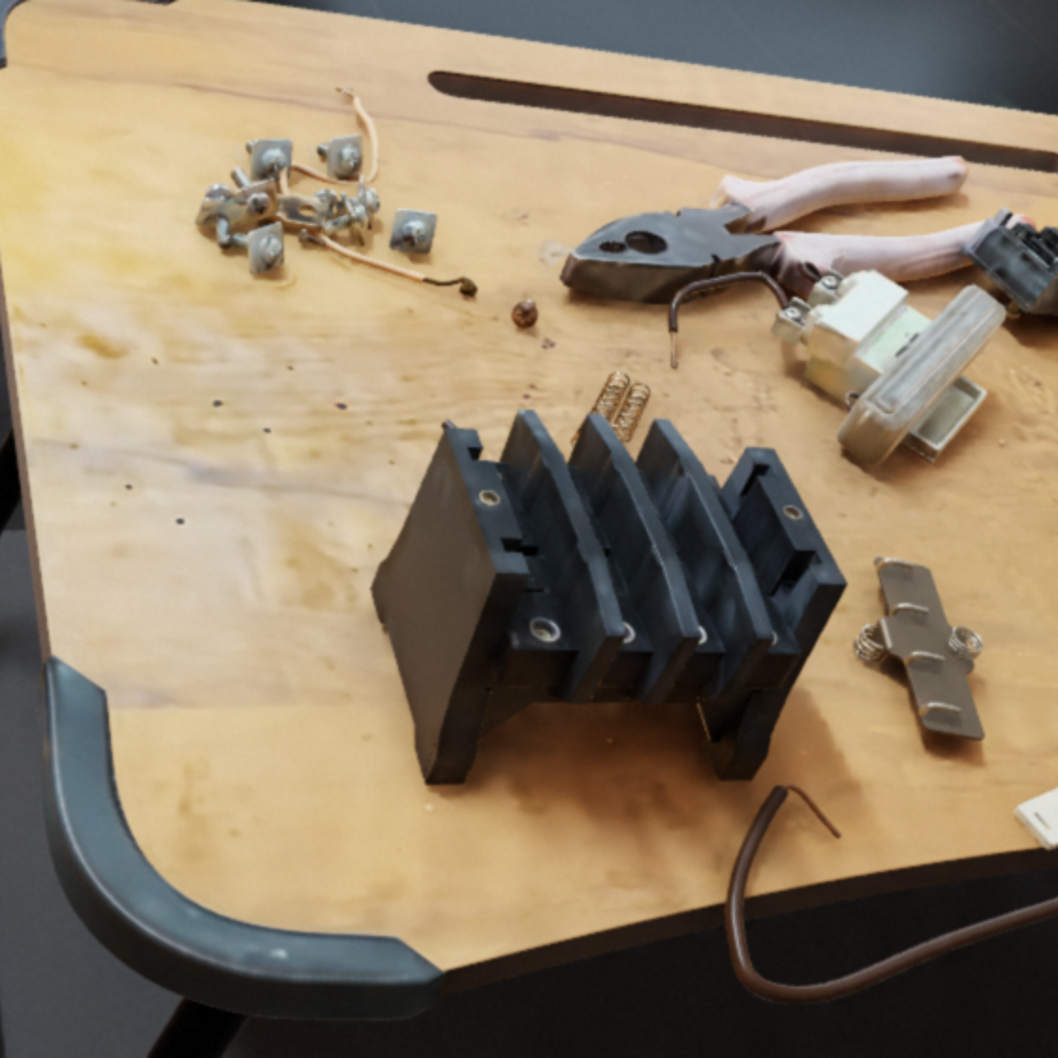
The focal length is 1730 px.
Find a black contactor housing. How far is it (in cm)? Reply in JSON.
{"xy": [615, 555], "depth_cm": 37.5}
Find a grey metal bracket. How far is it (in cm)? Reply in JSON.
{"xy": [948, 653], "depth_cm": 44.1}
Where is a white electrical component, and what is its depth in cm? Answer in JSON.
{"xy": [882, 386], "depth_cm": 49.8}
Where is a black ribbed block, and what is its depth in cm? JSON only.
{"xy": [1025, 252], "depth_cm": 57.8}
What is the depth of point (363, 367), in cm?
47.5
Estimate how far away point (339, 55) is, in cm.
60.3
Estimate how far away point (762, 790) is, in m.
0.40
